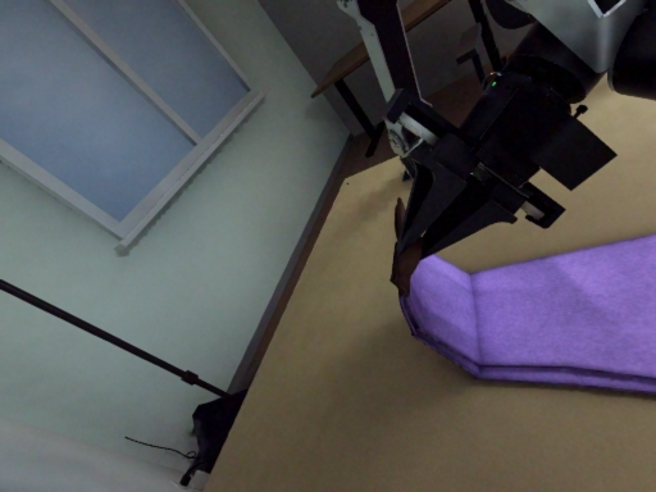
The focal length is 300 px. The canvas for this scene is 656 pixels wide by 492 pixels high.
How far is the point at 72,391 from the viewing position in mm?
1277

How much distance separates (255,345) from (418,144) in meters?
1.73

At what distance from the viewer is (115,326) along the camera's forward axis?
1.44m

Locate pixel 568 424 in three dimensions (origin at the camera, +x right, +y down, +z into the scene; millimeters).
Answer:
(194, 145, 247)

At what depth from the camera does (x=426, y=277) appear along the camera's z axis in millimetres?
340

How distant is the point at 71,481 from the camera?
2.252 ft

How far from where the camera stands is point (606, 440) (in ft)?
0.75

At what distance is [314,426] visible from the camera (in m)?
0.39

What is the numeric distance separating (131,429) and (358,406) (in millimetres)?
1532

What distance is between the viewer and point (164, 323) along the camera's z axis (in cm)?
159.4

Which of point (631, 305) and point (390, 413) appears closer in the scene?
point (631, 305)

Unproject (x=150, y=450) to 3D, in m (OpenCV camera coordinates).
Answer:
(-0.836, 0.962, 1.435)

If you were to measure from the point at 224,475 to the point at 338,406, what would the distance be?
20.5cm

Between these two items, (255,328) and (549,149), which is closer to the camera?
(549,149)

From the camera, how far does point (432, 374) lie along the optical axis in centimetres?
34.1

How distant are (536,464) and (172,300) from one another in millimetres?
1731

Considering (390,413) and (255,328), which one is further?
(255,328)
